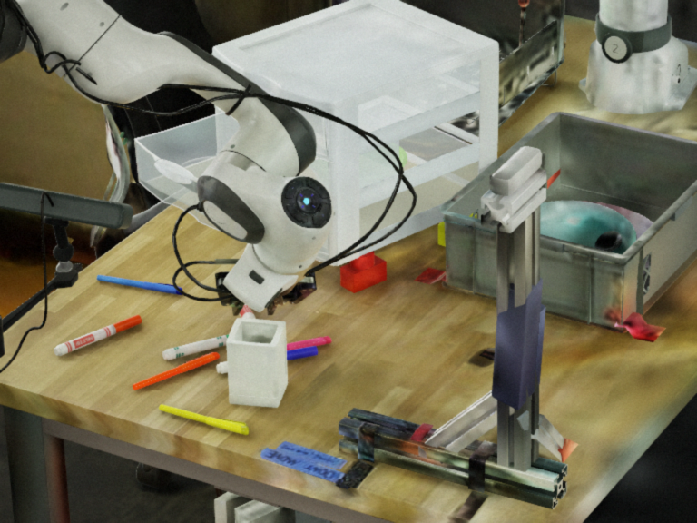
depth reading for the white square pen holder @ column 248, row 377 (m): 3.34
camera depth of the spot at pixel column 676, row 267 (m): 3.66
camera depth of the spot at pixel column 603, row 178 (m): 3.87
